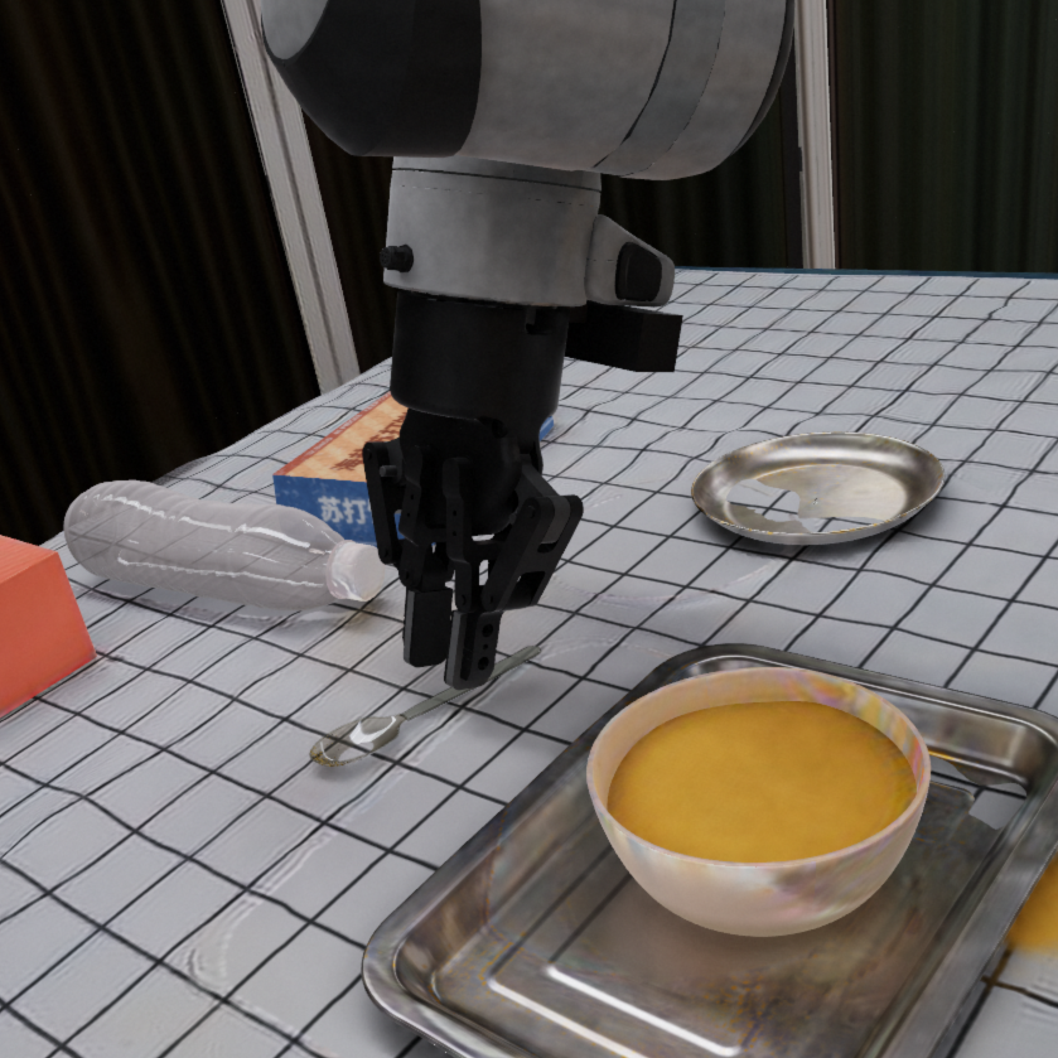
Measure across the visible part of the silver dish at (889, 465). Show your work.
True size: about 13.8 cm
Opposite edges: (691, 496), (944, 480)
Size in pixels = sqrt((944 - 691)^2 + (496 - 480)^2) = 254 px
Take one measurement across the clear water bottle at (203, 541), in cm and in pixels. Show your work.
True size: about 5.6 cm
Opposite edges: (194, 595), (211, 500)
Size in pixels = sqrt((211 - 194)^2 + (595 - 500)^2) = 97 px
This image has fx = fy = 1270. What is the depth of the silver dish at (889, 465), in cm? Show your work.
Distance = focal length * true size / size in pixels = 1270 * 13.8 / 254 = 69.0 cm
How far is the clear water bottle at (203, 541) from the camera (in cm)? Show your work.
Distance = focal length * true size / size in pixels = 1270 * 5.6 / 97 = 73.3 cm
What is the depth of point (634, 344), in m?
0.554
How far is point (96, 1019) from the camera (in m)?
0.474
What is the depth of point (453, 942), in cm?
46.9
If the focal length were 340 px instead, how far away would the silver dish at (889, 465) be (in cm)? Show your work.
Distance = focal length * true size / size in pixels = 340 * 13.8 / 254 = 18.5 cm
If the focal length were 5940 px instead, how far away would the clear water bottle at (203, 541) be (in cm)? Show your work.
Distance = focal length * true size / size in pixels = 5940 * 5.6 / 97 = 342.9 cm
